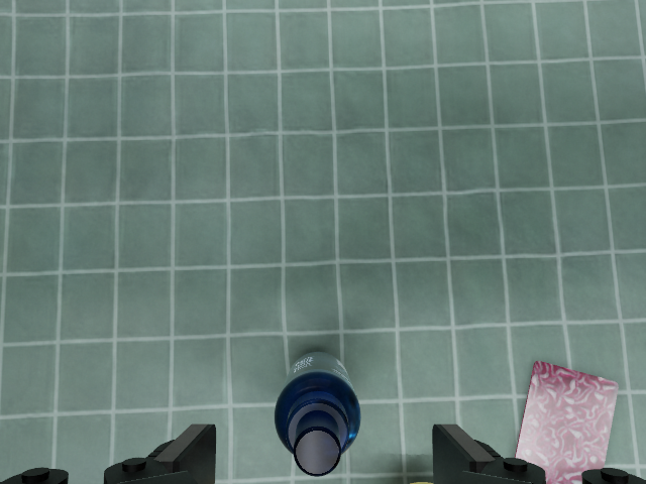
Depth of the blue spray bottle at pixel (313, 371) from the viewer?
Approx. 22.3 centimeters.
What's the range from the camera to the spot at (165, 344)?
Approx. 31.6 centimeters.
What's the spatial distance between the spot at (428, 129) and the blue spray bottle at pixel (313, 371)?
Approx. 19.8 centimeters.
